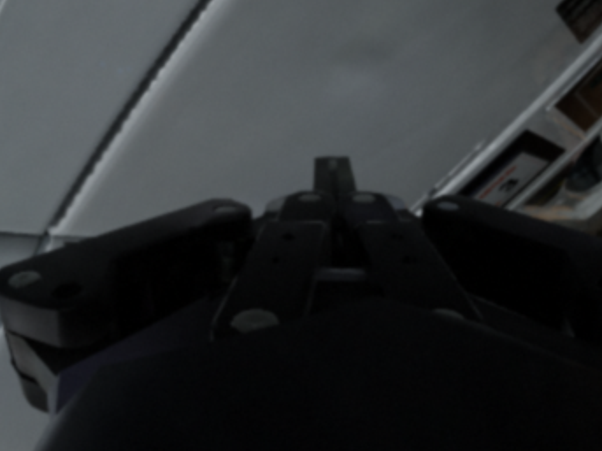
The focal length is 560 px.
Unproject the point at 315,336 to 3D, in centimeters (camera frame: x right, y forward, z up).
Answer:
(0.1, 3.8, -0.8)

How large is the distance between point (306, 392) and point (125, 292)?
0.284 ft

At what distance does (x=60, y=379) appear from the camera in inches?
2.77

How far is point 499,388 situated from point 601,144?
41.36 inches

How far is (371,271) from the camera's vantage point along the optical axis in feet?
0.300

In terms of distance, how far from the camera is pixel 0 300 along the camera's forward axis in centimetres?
8.6

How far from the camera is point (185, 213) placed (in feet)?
0.392

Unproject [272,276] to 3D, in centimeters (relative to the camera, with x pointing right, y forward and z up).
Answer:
(-0.4, 8.5, -0.8)

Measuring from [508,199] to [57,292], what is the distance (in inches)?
20.08

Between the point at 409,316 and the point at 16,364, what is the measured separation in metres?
0.084

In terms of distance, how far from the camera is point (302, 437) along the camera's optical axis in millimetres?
29

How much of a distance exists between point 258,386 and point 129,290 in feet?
0.274

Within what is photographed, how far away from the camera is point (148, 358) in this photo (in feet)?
0.144

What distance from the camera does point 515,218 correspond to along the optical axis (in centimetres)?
11.2

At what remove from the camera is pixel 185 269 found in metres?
0.122

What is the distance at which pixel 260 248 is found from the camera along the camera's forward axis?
0.309 feet

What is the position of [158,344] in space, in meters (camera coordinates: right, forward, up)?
(-0.021, 0.081, -0.018)
